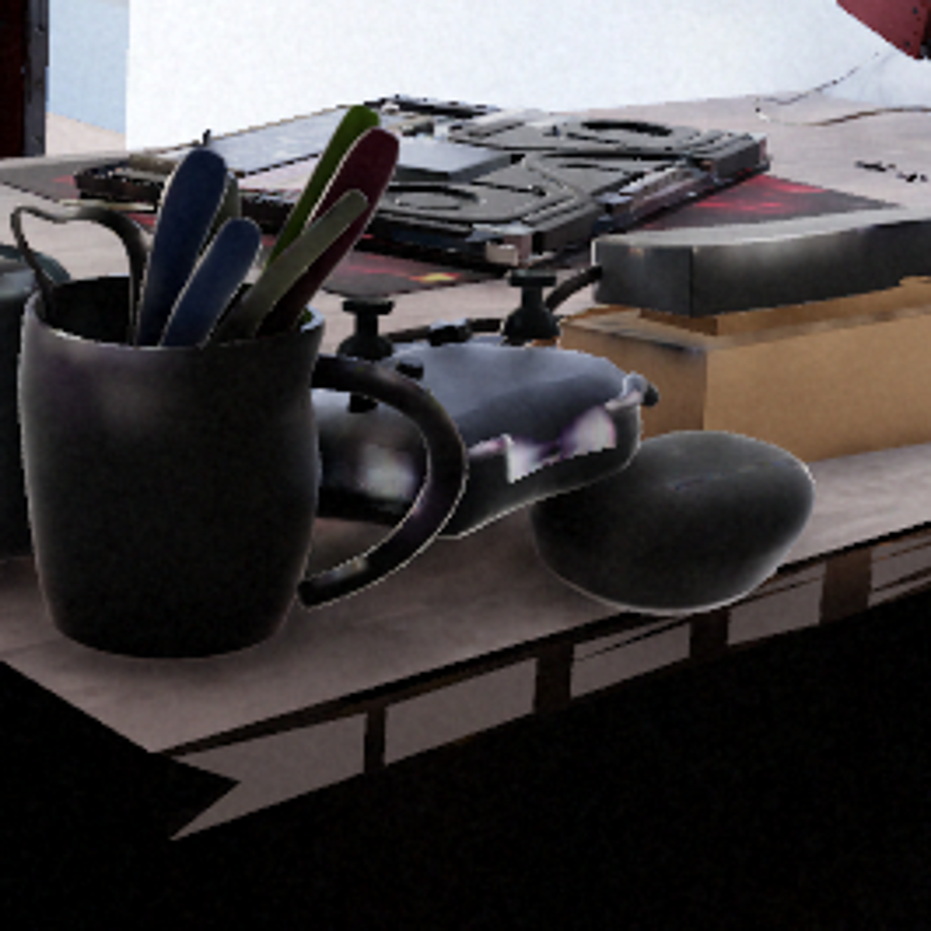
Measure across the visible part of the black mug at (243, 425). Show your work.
Physical span ≈ 11.3 cm
Edge pixels: (21, 434), (450, 417)
Apparent span = √((450 − 21)² + (434 − 417)²) = 429 px
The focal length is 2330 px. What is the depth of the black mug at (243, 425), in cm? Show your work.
Distance from the camera = focal length × physical span / apparent span = 2330 × 11.3 / 429 = 61.4 cm
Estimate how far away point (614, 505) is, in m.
0.67
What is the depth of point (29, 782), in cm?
62.3
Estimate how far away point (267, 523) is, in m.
0.62
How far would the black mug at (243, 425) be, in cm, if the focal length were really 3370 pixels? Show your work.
Distance from the camera = focal length × physical span / apparent span = 3370 × 11.3 / 429 = 88.8 cm
